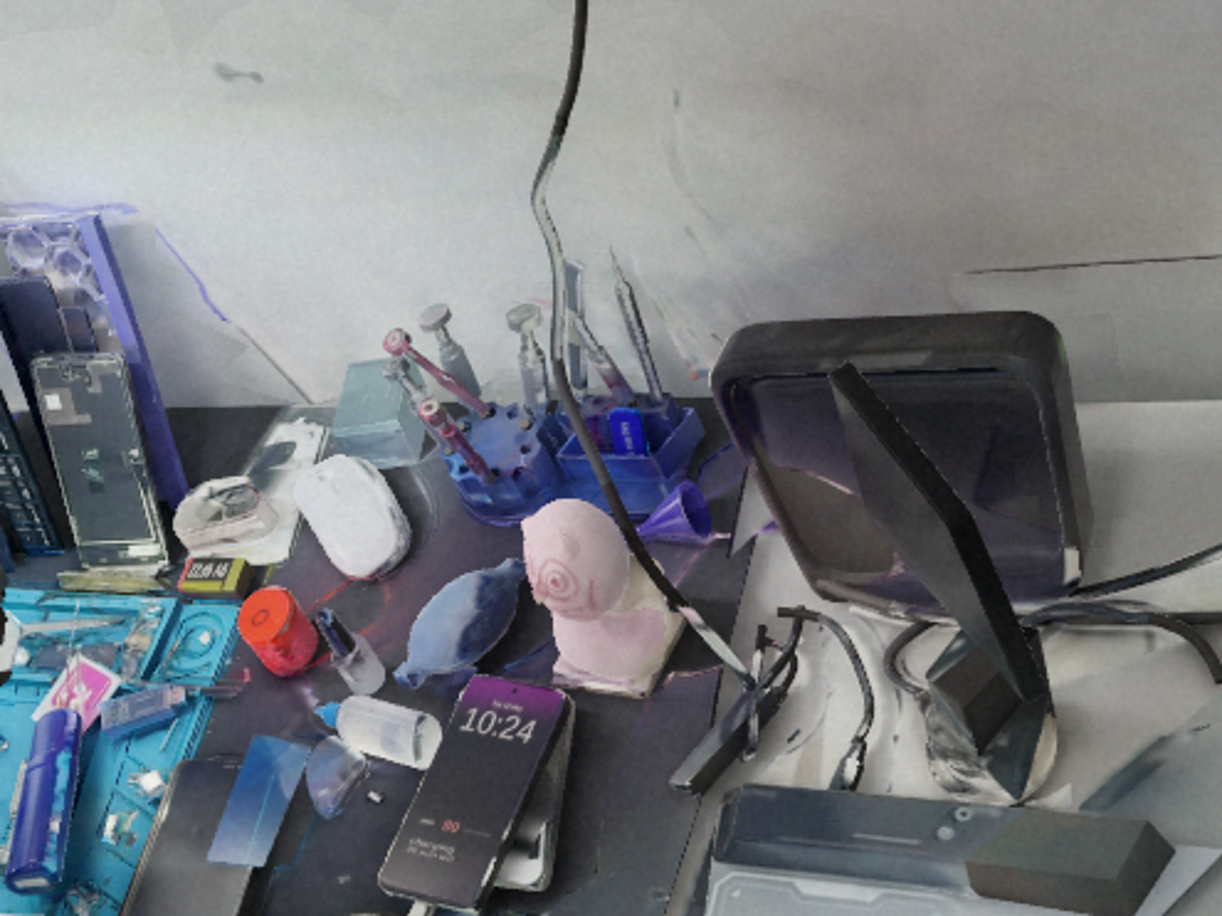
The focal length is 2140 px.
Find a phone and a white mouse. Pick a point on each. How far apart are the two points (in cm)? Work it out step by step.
Phone: at (490, 754), depth ≈ 126.9 cm
White mouse: at (361, 551), depth ≈ 140.8 cm
Difference across the image ≈ 14.7 cm
Depth difference = 140.8 - 126.9 = 13.9 cm
Total distance = √(difference across the image² + depth difference²) = √(14.7² + 13.9²) = 20.2 cm
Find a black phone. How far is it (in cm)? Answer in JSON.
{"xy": [169, 909], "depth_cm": 130.4}
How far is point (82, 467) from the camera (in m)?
1.470
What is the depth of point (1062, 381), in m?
1.165
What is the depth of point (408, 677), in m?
1.310
